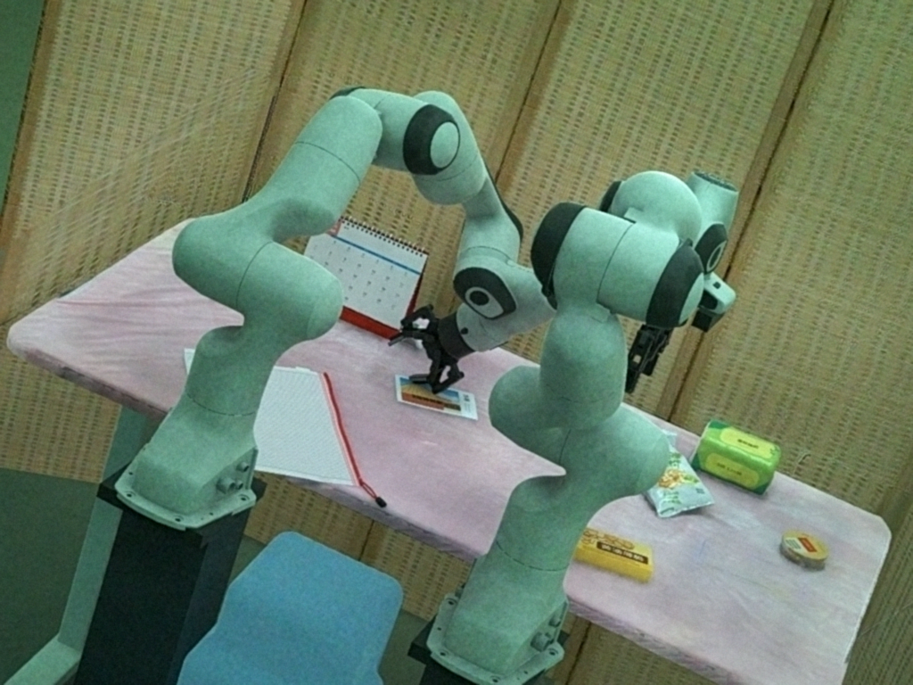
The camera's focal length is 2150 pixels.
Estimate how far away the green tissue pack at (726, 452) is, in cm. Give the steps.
Physical span ≈ 14.0 cm
Edges: (698, 441), (774, 473)
Span in the image = √((774 − 698)² + (473 − 441)²) = 82 px
Distance = focal length × physical span ÷ span in the image = 2150 × 14.0 ÷ 82 = 367.1 cm
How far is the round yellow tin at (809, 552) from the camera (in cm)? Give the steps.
Physical span ≈ 7.7 cm
Edges: (782, 539), (824, 560)
Span in the image = √((824 − 782)² + (560 − 539)²) = 47 px
Distance = focal length × physical span ÷ span in the image = 2150 × 7.7 ÷ 47 = 352.2 cm
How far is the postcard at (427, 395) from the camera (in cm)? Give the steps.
Physical span ≈ 14.1 cm
Edges: (395, 387), (475, 407)
Span in the image = √((475 − 395)² + (407 − 387)²) = 82 px
Distance = focal length × physical span ÷ span in the image = 2150 × 14.1 ÷ 82 = 369.7 cm
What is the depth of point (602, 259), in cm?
259.8
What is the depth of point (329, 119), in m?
3.032
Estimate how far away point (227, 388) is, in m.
3.018
